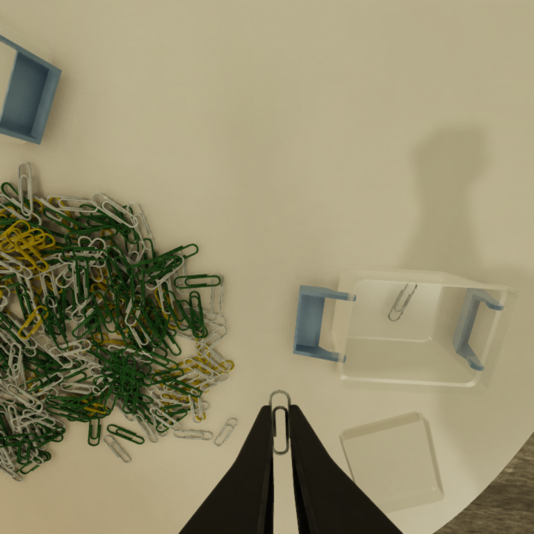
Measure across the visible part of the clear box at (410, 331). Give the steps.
Real size ≈ 10.3 cm
Edge pixels: (295, 324), (506, 337)
Apparent size = √((506 - 295)² + (337 - 324)²) = 211 px
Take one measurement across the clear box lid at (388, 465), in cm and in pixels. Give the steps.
Real size ≈ 6.4 cm
Edge pixels: (351, 475), (435, 453)
Apparent size = √((435 - 351)² + (475 - 453)²) = 87 px
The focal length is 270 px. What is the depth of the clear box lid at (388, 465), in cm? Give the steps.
Depth = focal length × real size / apparent size = 270 × 6.4 / 87 = 19.9 cm
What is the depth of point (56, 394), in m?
0.186
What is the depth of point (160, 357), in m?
0.176
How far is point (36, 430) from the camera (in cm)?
19.6
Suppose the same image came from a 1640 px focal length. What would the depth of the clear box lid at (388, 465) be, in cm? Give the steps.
Depth = focal length × real size / apparent size = 1640 × 6.4 / 87 = 120.6 cm
